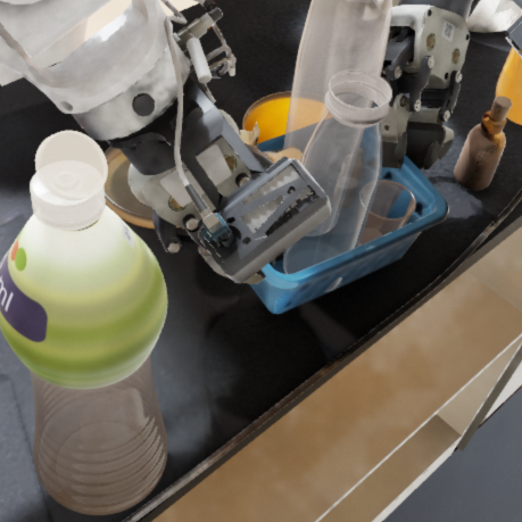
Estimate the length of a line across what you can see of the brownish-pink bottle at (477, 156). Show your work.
True span ≈ 3.5 cm
Opposite edges: (461, 150), (497, 165)
Span in the image = √((497 − 461)² + (165 − 150)²) = 39 px
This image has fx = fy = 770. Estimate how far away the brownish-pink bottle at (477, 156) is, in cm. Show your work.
Distance = focal length × true span / span in the image = 770 × 3.5 / 39 = 69.1 cm
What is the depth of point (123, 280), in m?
0.35
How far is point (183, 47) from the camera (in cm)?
45.4
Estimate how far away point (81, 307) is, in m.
0.34
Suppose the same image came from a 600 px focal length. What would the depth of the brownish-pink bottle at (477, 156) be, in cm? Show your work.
Distance = focal length × true span / span in the image = 600 × 3.5 / 39 = 53.8 cm
